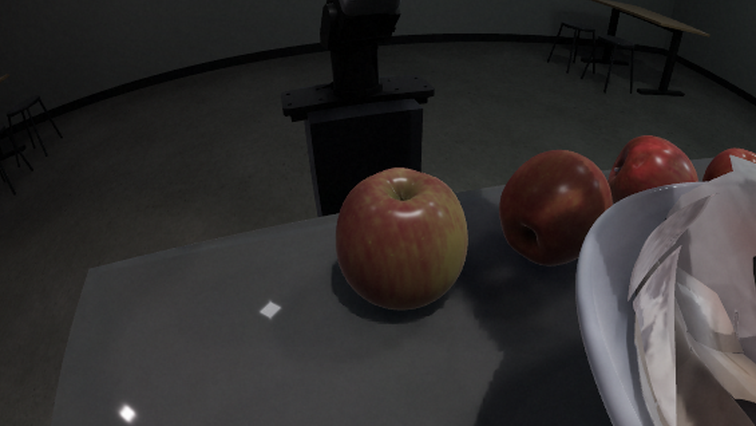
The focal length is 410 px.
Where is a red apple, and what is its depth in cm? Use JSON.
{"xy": [562, 204], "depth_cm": 23.8}
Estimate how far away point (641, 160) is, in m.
0.29
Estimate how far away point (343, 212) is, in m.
0.22
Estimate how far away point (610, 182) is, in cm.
31.9
